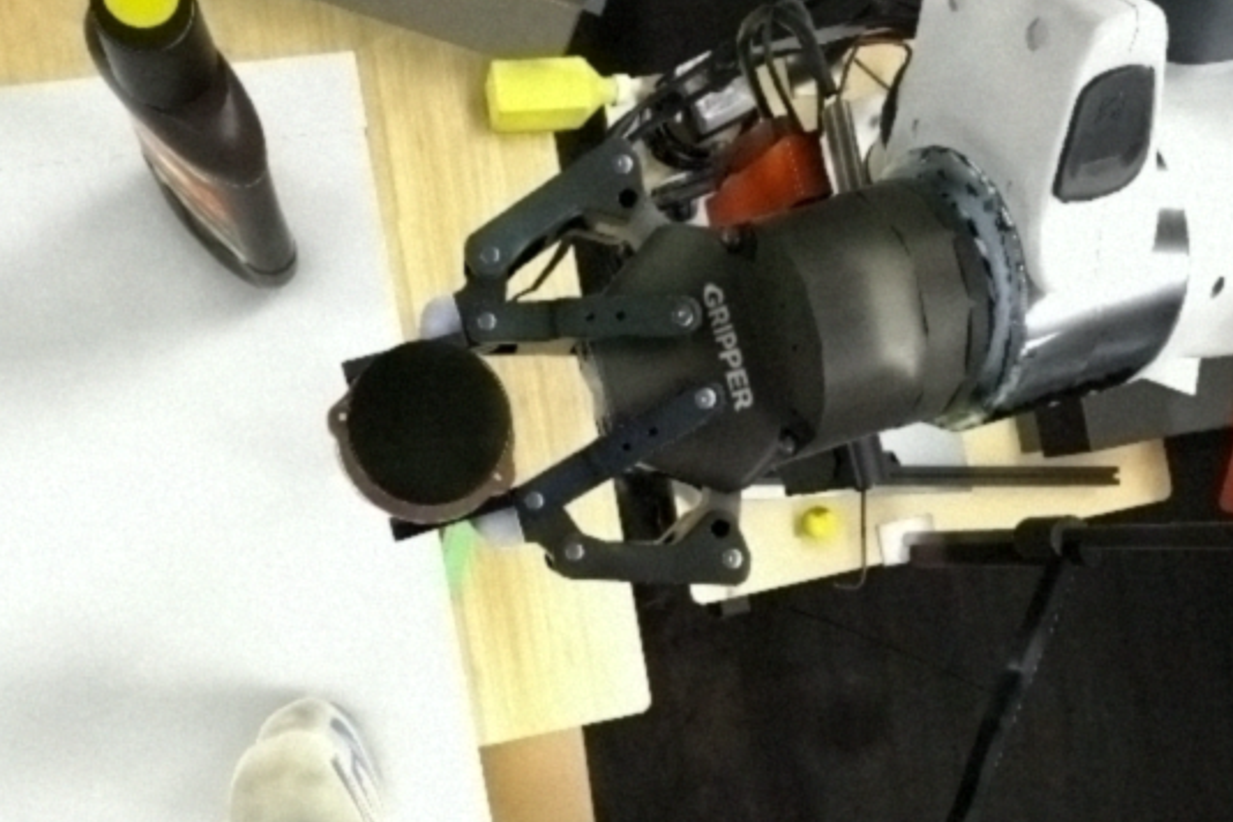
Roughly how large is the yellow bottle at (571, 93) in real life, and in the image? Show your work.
True span ≈ 13.6 cm
Endpoints: (487, 98), (630, 90)
Apparent span = √((630 − 487)² + (98 − 90)²) = 143 px
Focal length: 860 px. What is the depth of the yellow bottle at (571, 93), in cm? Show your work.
Depth = focal length × true span / apparent span = 860 × 13.6 / 143 = 81.8 cm
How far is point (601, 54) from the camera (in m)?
1.922
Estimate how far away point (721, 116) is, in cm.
102.4
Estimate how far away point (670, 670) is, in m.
1.901
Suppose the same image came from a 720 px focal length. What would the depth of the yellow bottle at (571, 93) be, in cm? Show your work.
Depth = focal length × true span / apparent span = 720 × 13.6 / 143 = 68.5 cm
